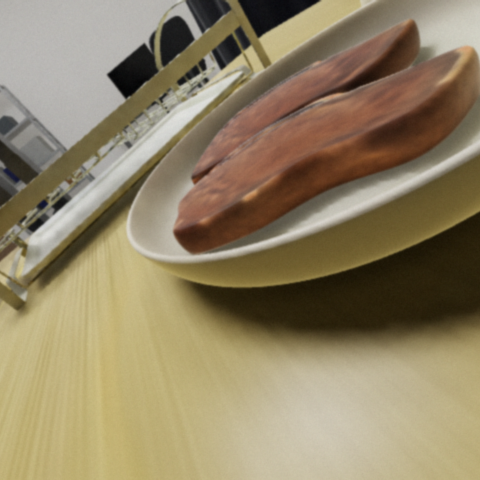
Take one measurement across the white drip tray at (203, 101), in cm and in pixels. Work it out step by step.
True size ≈ 38.7 cm
Opposite edges: (24, 264), (217, 83)
Size in pixels = √((217 - 24)² + (264 - 83)²) = 265 px
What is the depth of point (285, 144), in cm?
13.0
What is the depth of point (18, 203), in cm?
27.3
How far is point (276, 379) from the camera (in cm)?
8.3
